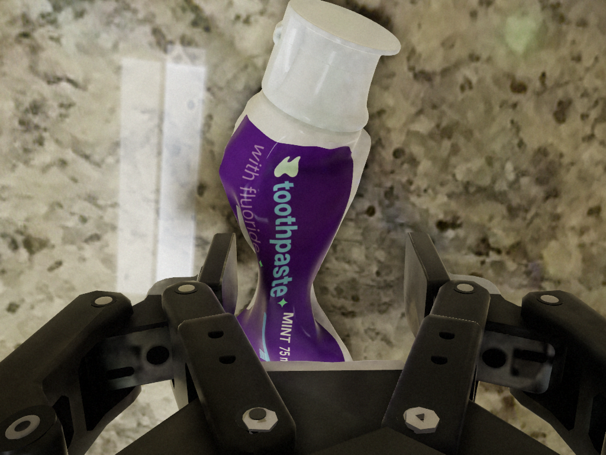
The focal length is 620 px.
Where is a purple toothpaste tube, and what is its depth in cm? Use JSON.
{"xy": [278, 147], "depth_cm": 16.3}
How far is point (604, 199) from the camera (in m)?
0.199
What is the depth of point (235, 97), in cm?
18.7
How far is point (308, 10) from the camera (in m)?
0.158
